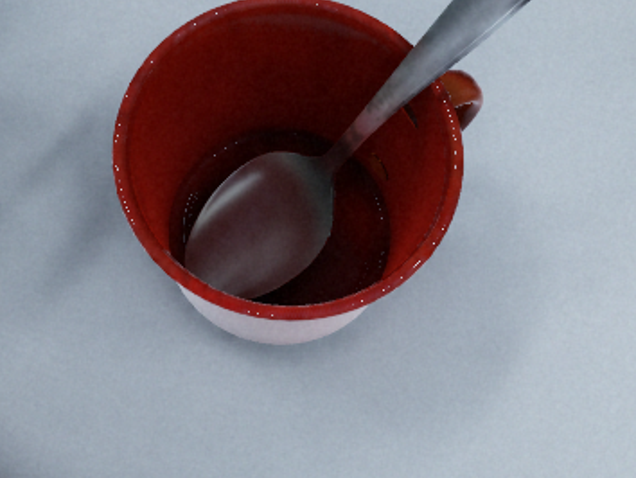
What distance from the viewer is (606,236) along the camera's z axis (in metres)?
0.254

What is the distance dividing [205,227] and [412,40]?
0.115 metres

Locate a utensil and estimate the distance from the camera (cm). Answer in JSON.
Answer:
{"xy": [247, 218], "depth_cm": 22.5}

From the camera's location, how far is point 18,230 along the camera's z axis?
23.4 centimetres

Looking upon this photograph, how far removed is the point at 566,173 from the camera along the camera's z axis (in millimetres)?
259

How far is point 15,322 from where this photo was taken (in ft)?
0.740

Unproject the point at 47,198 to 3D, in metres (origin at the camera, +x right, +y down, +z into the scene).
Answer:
(-0.098, -0.014, 0.239)

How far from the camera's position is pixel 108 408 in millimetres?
221

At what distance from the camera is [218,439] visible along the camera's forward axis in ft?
0.728

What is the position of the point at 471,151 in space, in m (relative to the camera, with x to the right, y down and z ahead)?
(0.058, -0.033, 0.258)

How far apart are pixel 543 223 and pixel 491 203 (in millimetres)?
22

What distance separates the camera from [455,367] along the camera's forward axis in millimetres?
235

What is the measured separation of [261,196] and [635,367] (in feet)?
0.499

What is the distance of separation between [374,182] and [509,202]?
5.2 centimetres

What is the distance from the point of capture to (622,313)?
0.246m
